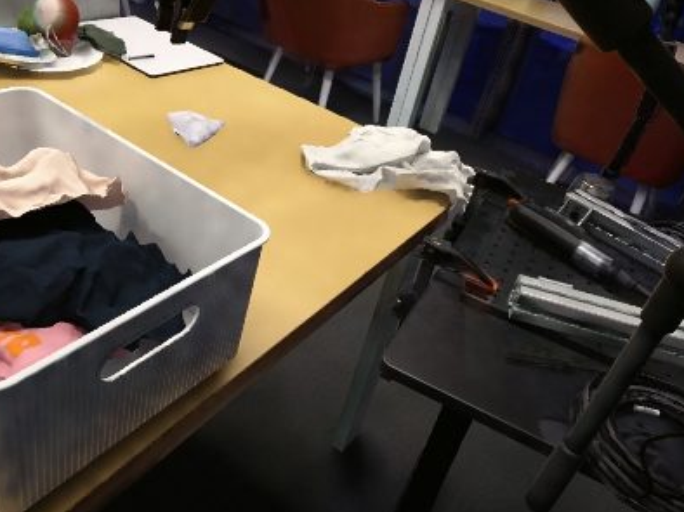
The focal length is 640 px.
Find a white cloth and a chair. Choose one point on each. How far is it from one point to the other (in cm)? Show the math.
White cloth: at (358, 169), depth ≈ 105.1 cm
Chair: at (334, 0), depth ≈ 249.2 cm
Gap in the image plane ≈ 83.0 cm
Depth gap = 249.2 - 105.1 = 144.1 cm
Straight-line distance = √(gap in the image plane² + depth gap²) = √(83.0² + 144.1²) = 166.3 cm
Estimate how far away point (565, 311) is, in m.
0.72
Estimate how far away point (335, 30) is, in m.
2.58
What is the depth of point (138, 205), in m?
0.69
